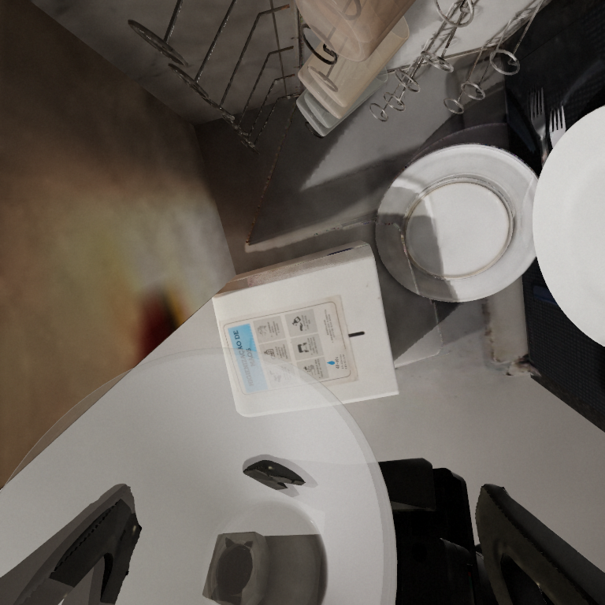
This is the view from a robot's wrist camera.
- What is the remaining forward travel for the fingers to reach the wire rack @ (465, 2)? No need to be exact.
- approx. 28 centimetres
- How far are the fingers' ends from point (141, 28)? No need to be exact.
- approx. 25 centimetres
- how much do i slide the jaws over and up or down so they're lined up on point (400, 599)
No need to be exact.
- right 4 centimetres; down 8 centimetres
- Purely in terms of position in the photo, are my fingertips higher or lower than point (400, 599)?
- higher
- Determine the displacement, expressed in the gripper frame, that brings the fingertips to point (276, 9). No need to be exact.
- left 3 centimetres; up 21 centimetres; forward 35 centimetres
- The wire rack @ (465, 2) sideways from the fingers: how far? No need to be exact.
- right 13 centimetres
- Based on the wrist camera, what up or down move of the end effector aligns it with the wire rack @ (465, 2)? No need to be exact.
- up 19 centimetres
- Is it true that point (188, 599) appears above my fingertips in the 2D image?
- no
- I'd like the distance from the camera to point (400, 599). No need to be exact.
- approx. 14 centimetres
